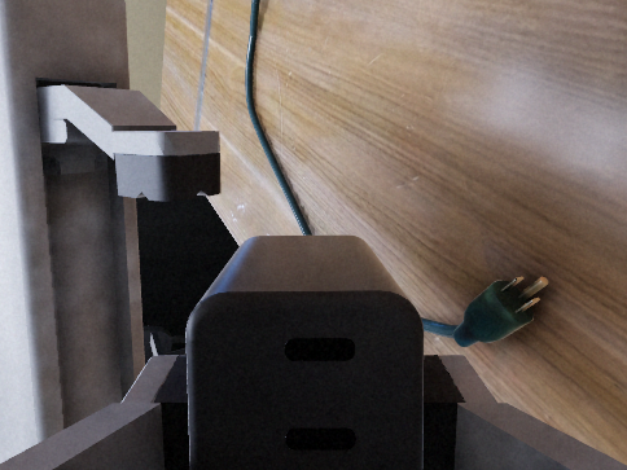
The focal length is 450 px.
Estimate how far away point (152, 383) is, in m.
0.075
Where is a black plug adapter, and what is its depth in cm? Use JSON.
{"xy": [316, 452], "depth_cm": 5.6}
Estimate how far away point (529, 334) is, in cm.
24.9
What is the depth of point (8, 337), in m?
0.124
